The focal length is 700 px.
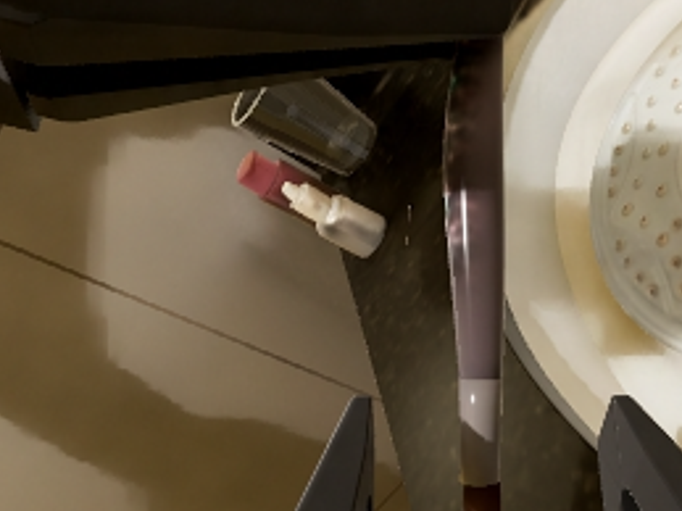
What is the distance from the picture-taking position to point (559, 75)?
1.502 feet

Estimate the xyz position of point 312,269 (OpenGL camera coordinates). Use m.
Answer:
(-0.024, -0.019, -0.690)

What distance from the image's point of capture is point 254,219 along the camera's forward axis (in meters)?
0.655

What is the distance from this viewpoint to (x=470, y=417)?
0.119m

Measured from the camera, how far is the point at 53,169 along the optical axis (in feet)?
2.000

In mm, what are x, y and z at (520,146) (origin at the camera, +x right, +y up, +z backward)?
(116, 66, -442)

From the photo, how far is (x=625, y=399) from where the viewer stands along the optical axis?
10.6 cm

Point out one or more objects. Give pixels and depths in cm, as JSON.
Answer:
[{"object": "makeup brush", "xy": [483, 388], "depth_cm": 11.8}, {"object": "clear drinking glass", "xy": [275, 111], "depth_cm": 50.8}]

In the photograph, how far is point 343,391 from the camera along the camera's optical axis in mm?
777

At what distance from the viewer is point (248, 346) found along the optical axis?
727 mm

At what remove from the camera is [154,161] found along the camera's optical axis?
24.26 inches
